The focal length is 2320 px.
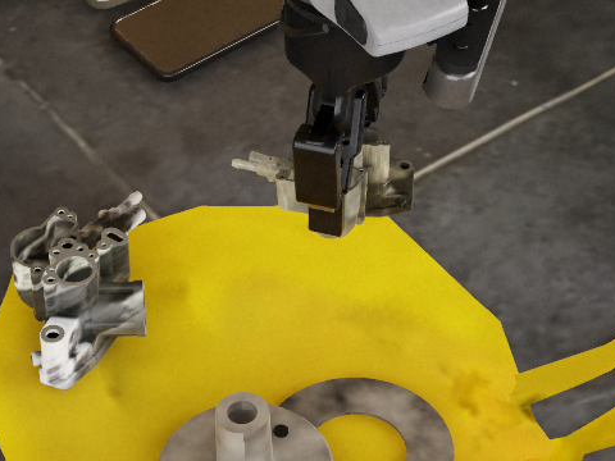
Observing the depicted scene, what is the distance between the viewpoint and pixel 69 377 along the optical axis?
1.453 metres

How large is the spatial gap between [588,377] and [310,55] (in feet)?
0.918

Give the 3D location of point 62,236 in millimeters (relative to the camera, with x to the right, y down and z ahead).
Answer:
(-160, 4, 1511)

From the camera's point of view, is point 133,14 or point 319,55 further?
point 133,14

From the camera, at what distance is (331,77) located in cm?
139.0

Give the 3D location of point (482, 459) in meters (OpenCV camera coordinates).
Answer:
(0.108, 0.141, 1.427)

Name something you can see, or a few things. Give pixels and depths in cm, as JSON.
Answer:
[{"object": "carburettor", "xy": [78, 275], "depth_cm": 146.0}, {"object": "flat grey ring", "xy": [433, 444], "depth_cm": 142.8}]

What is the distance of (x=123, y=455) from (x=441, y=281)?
0.253 meters

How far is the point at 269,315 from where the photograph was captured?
1508 millimetres

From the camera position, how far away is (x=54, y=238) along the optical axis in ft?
4.964

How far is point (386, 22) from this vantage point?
130.6 centimetres

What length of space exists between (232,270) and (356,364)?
11.4cm

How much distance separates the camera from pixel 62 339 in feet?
4.696

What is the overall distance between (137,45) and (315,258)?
246 mm

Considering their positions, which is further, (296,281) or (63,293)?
(296,281)

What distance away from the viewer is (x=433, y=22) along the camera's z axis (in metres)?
1.315

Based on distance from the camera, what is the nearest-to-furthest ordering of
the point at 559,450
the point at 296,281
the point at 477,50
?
the point at 477,50, the point at 559,450, the point at 296,281

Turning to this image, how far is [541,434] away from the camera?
144.0 centimetres
